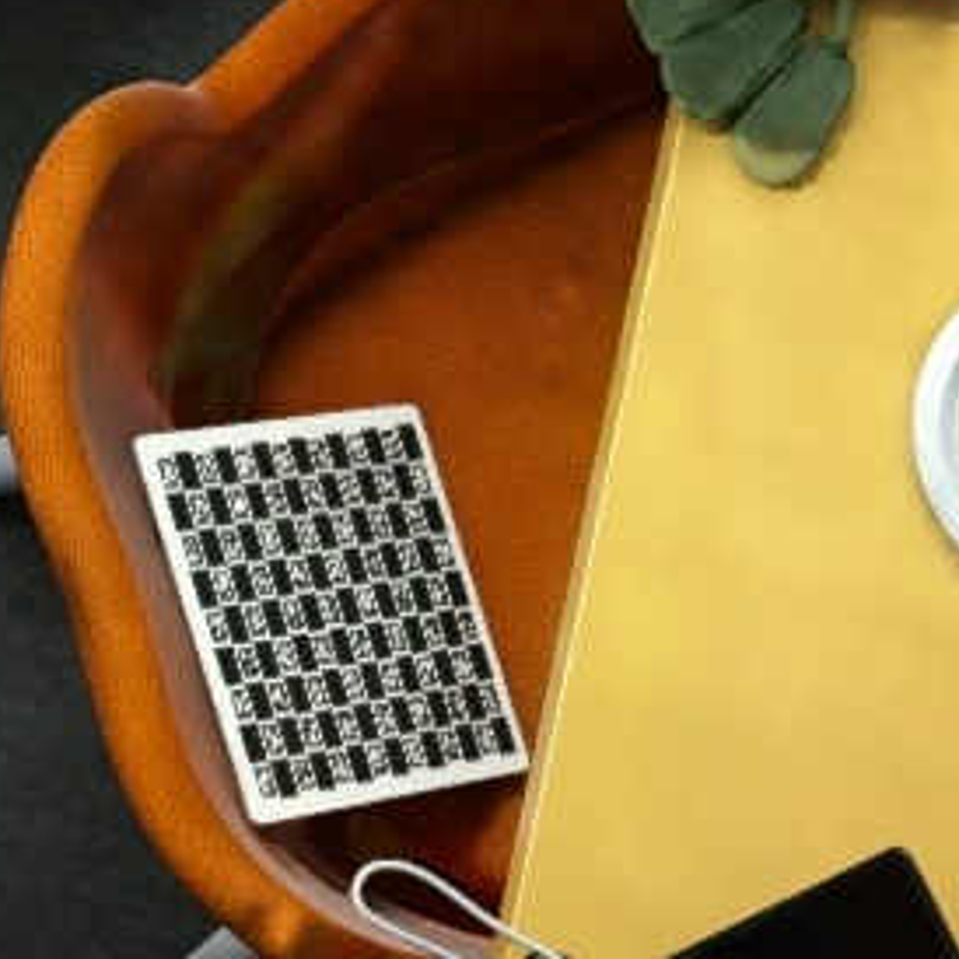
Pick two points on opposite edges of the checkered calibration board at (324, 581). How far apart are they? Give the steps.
Real span ≈ 20.0 cm
Edge pixels: (274, 420), (392, 797)
Apparent span = √((392 - 274)² + (797 - 420)²) = 395 px
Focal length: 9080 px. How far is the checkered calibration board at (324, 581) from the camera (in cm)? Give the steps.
Distance from the camera = focal length × real span / apparent span = 9080 × 20.0 / 395 = 459.7 cm
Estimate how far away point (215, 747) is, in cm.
444.1
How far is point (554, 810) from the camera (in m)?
4.404
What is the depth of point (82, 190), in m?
4.341
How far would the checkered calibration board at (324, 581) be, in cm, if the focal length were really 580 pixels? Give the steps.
Distance from the camera = focal length × real span / apparent span = 580 × 20.0 / 395 = 29.4 cm
